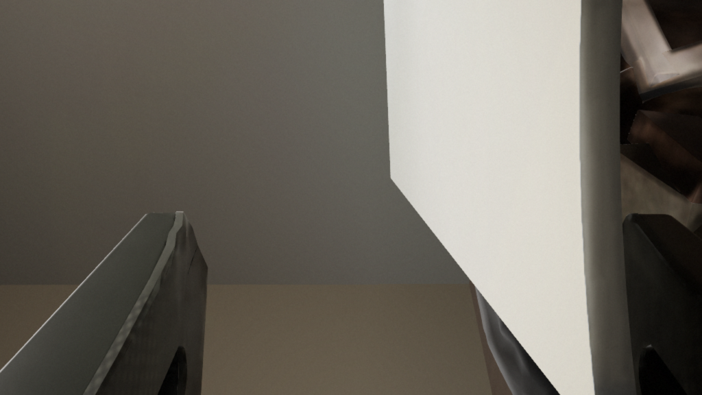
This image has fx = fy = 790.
[request] When you look at this photo, can you tell me which of the two, the spot at (104, 361) or the spot at (645, 196), is positioned farther away from the camera that took it? Tell me briefly.
[reply] The spot at (645, 196) sits farther back.
[request] How far from the spot at (670, 342) is the spot at (645, 196)? Give it in m. Tell me briefly.
[reply] About 0.755 metres, straight-line.
[request] How far into the scene is the spot at (91, 350), counting from the camera? Give it in m. Tell me briefly.
[reply] 0.062 metres.
[request] What's the camera's distance to the spot at (450, 190)? Give it in m. Tell me briefly.
[reply] The camera is 0.040 metres from the spot at (450, 190).
[request] Is the spot at (670, 342) less than 0.15 metres from the camera?
[reply] yes
[request] Which one is farther, camera-wise: the spot at (678, 258) or the spot at (670, 97)? Tell me briefly.
[reply] The spot at (670, 97) is deeper.
[request] For the log: distance between the spot at (91, 350) and the spot at (104, 361)? Give it in m. Tell me briefly.
[reply] It comes to 0.002 metres.
